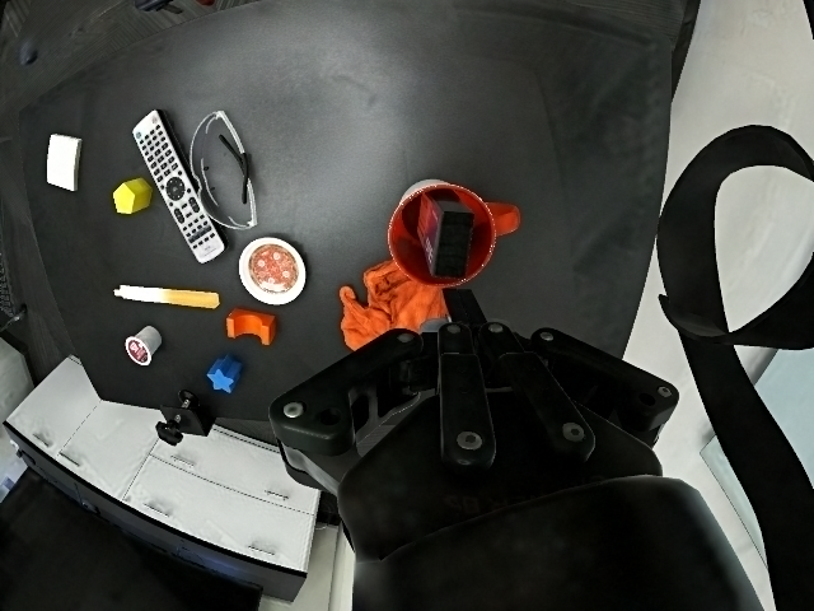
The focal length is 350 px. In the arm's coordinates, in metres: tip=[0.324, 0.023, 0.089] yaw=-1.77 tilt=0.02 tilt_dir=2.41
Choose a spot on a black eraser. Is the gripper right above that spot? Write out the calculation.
Black eraser: at (448, 218)
Where the gripper would land: (433, 237)
Offset right in the picture ≈ 0.009 m
Offset up in the picture ≈ 0.021 m
Picture right, in the arm's axes = (cos(yaw), sin(yaw)) = (cos(-1.77), sin(-1.77)) = (-0.198, -0.980)
Picture up, in the arm's axes = (-sin(yaw), cos(yaw)) = (0.980, -0.198)
Move = offset right * picture right + offset up * picture up = 0.009 * (-0.198, -0.980) + 0.021 * (0.980, -0.198) = (0.019, -0.013) m
New position = tip + move = (0.324, 0.023) + (0.019, -0.013) = (0.343, 0.010) m
Distance to move = sqrt(0.019^2 + (-0.013)^2) = 0.023 m
Lined up (within 0.02 m)? 0.023 >= 0.02, so no
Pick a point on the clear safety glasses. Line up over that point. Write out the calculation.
Clear safety glasses: at (199, 169)
Where the gripper would land: (433, 237)
Offset right in the picture ≈ -0.264 m
Offset up in the picture ≈ 0.062 m
Picture right, in the arm's axes = (cos(yaw), sin(yaw)) = (cos(-1.77), sin(-1.77)) = (-0.198, -0.980)
Picture up, in the arm's axes = (-sin(yaw), cos(yaw)) = (0.980, -0.198)
Move = offset right * picture right + offset up * picture up = -0.264 * (-0.198, -0.980) + 0.062 * (0.980, -0.198) = (0.113, 0.246) m
New position = tip + move = (0.324, 0.023) + (0.113, 0.246) = (0.437, 0.269) m
Distance to move = sqrt(0.113^2 + 0.246^2) = 0.271 m
Lined up already (within 0.02 m)? 0.271 >= 0.02, so no
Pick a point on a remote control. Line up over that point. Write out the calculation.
Remote control: at (176, 175)
Where the gripper would land: (433, 237)
Offset right in the picture ≈ -0.292 m
Offset up in the picture ≈ 0.060 m
Picture right, in the arm's axes = (cos(yaw), sin(yaw)) = (cos(-1.77), sin(-1.77)) = (-0.198, -0.980)
Picture up, in the arm's axes = (-sin(yaw), cos(yaw)) = (0.980, -0.198)
Move = offset right * picture right + offset up * picture up = -0.292 * (-0.198, -0.980) + 0.060 * (0.980, -0.198) = (0.117, 0.274) m
New position = tip + move = (0.324, 0.023) + (0.117, 0.274) = (0.441, 0.297) m
Distance to move = sqrt(0.117^2 + 0.274^2) = 0.298 m
Lined up already (within 0.02 m)? 0.298 >= 0.02, so no
